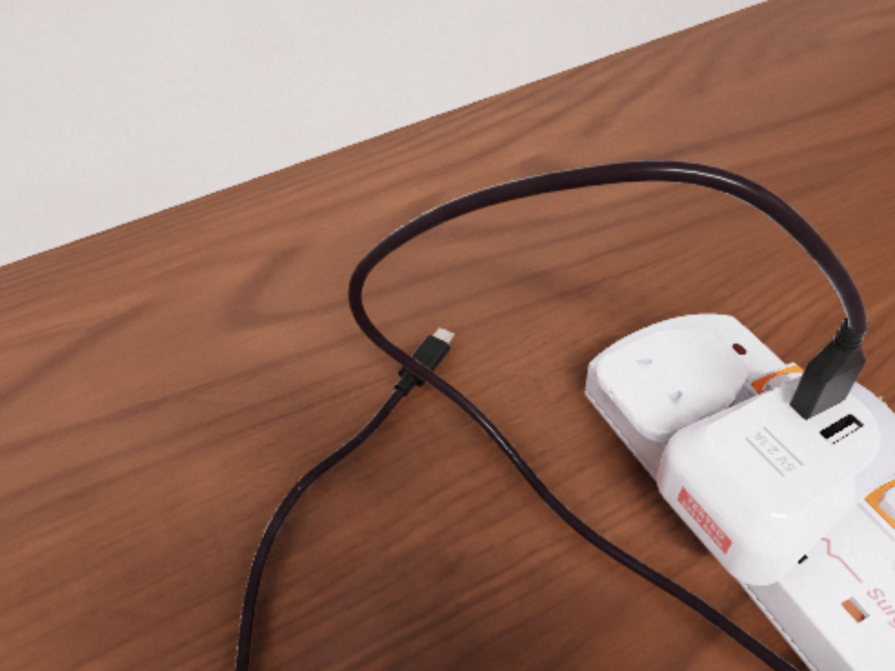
Please work out how wide the white charger at <750, 482> is. Roughly is fine. 4 cm
real length of the white charger at <750, 482>? Roughly is fine. 7 cm
If you measured straight from the white charger at <750, 482> to the white socket cover at <683, 375> with a ruler, what would you get? Roughly is fine. 7 cm
